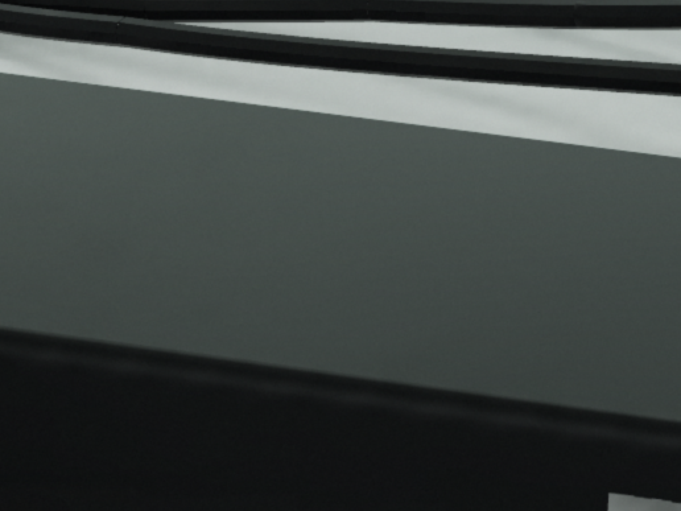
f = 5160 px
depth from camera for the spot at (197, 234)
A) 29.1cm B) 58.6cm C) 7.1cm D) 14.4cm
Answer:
B
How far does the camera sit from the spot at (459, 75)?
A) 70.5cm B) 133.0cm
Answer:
A
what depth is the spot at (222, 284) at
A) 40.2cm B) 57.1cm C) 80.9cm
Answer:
B
